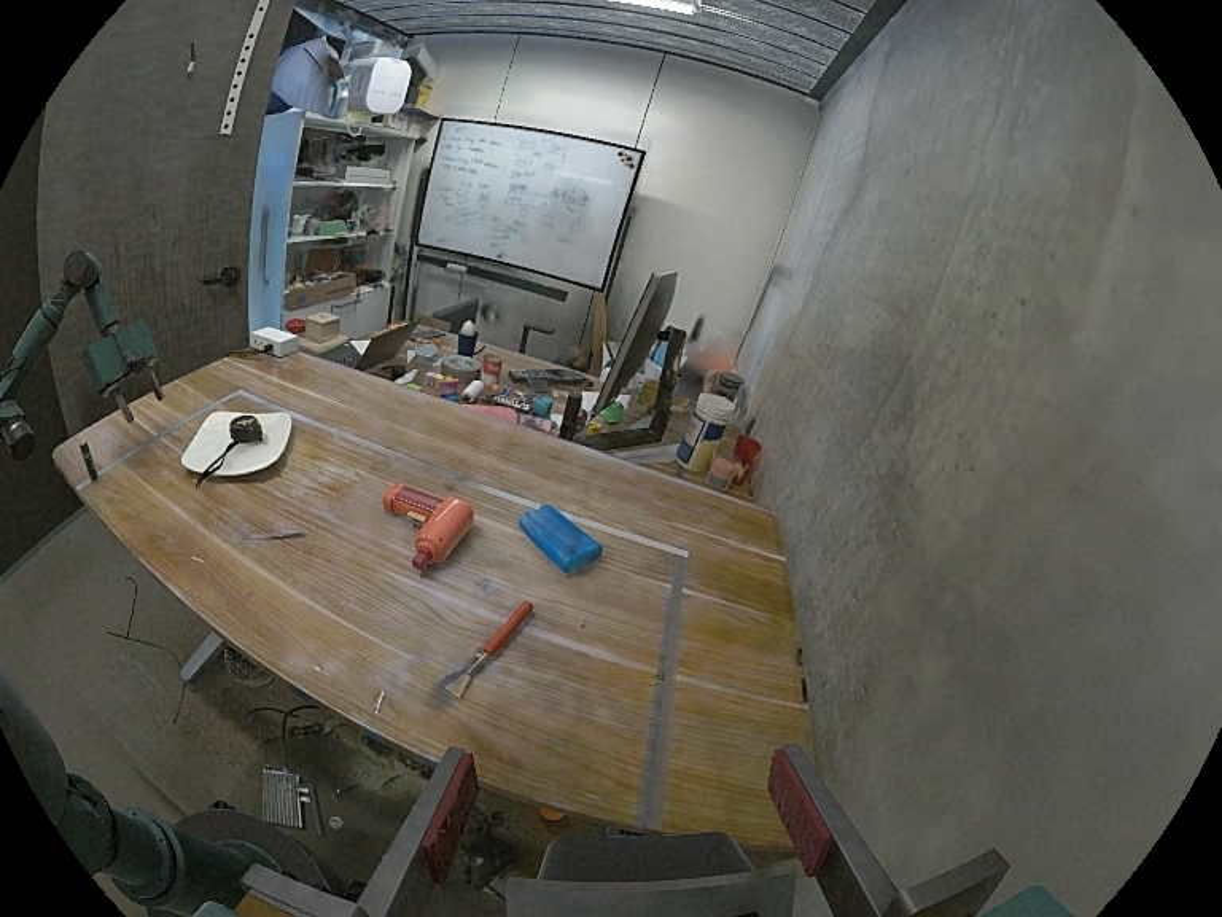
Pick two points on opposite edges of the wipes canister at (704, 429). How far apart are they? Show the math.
Physical size ≈ 22.7 cm
Opposite edges: (687, 469), (719, 396)
Apparent size = √((719 - 687)² + (469 - 396)²) = 80 px
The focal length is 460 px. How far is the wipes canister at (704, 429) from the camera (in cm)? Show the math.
Distance = focal length · physical size / apparent size = 460 · 22.7 / 80 = 130.5 cm
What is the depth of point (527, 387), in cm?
149.2
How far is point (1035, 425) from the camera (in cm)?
31.9
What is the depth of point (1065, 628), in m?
0.22
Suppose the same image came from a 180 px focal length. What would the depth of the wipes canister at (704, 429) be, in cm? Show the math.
Distance = focal length · physical size / apparent size = 180 · 22.7 / 80 = 51.1 cm
